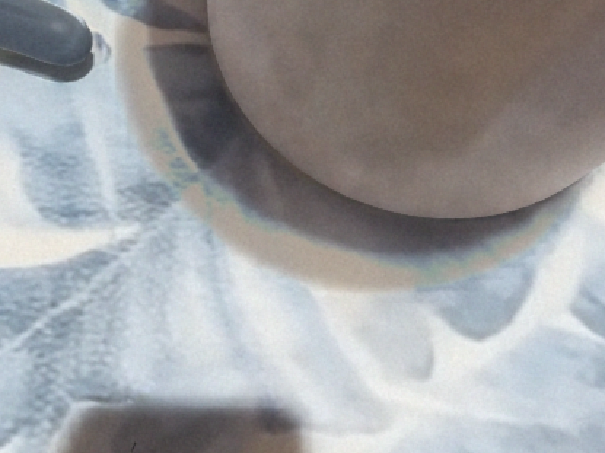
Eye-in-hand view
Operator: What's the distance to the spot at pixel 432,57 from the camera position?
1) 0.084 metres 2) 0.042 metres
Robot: 1) 0.084 metres
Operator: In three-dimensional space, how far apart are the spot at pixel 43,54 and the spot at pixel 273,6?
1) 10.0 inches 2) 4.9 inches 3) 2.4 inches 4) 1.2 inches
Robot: 3) 2.4 inches
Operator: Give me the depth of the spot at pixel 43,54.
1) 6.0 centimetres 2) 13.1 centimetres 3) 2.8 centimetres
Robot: 2) 13.1 centimetres
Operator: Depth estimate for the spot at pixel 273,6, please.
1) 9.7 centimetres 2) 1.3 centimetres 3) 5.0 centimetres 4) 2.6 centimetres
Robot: 1) 9.7 centimetres
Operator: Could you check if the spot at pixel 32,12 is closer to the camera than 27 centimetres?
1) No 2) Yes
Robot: 2) Yes
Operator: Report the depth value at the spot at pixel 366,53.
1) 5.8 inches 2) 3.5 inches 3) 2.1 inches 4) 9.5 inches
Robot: 2) 3.5 inches
